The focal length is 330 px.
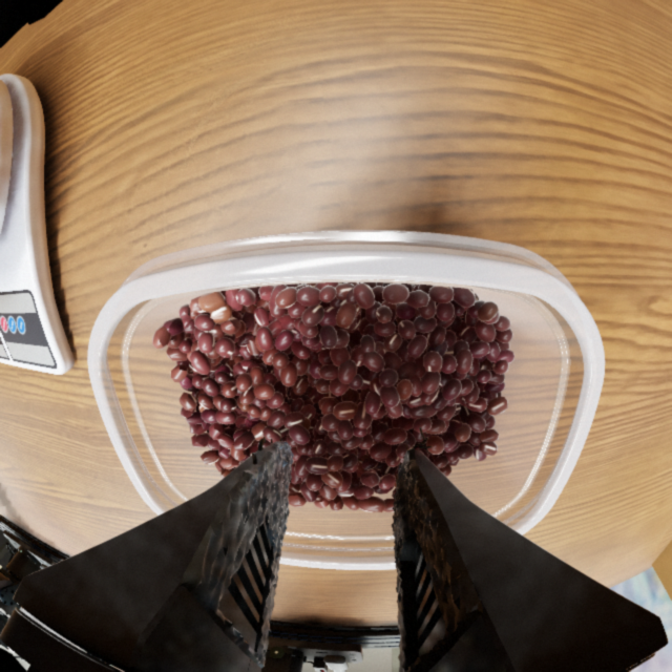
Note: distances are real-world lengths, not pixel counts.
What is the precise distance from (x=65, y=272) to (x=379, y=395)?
0.650 feet

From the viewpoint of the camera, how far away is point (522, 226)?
5.01 inches

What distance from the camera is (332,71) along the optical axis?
0.363 feet

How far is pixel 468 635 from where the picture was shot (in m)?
0.027

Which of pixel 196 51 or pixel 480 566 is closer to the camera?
pixel 480 566

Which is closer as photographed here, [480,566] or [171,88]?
[480,566]

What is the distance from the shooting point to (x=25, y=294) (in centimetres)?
13.7

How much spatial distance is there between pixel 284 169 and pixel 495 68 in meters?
0.110

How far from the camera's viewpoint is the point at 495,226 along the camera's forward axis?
12.9 cm

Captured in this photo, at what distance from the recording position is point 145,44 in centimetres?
10.4

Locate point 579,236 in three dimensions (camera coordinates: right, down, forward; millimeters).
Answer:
(119, -49, 125)

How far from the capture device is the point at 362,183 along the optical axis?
5.06 inches

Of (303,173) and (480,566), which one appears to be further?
(303,173)

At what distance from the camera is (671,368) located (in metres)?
0.141

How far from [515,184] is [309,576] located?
321mm

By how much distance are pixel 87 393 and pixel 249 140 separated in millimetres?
197

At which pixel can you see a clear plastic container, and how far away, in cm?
(540,313), 7.7 cm

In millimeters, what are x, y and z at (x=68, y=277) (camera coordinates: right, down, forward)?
(-166, -36, 155)
